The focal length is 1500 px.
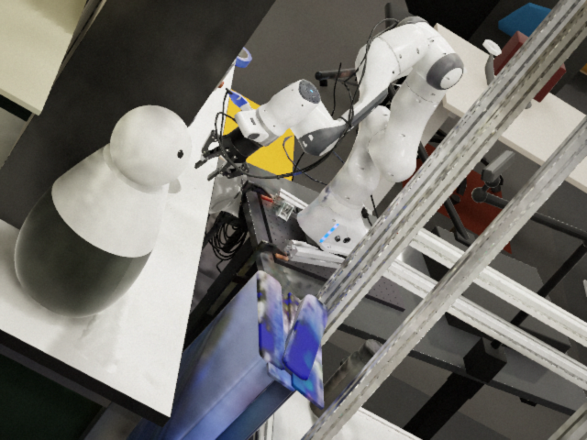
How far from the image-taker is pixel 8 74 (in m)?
2.80

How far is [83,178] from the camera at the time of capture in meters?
3.02

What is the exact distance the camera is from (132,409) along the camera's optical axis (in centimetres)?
310.0

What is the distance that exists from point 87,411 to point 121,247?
0.41 m

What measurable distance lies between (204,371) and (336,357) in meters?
2.03

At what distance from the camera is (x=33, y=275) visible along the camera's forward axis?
3.08m

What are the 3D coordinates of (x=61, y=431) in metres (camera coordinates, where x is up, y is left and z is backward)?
(-0.460, 0.504, -3.253)

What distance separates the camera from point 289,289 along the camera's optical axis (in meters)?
3.99

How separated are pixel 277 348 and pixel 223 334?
0.21 meters

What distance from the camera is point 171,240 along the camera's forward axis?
361.3cm

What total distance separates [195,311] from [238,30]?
1468 mm

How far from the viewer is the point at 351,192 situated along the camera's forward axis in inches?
160.36

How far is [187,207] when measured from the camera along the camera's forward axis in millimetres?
3771

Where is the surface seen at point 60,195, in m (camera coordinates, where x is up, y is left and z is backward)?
(0.049, 0.474, -3.041)

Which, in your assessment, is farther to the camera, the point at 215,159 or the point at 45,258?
the point at 215,159

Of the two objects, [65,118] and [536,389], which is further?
[536,389]

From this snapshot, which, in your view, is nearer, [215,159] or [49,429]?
[49,429]
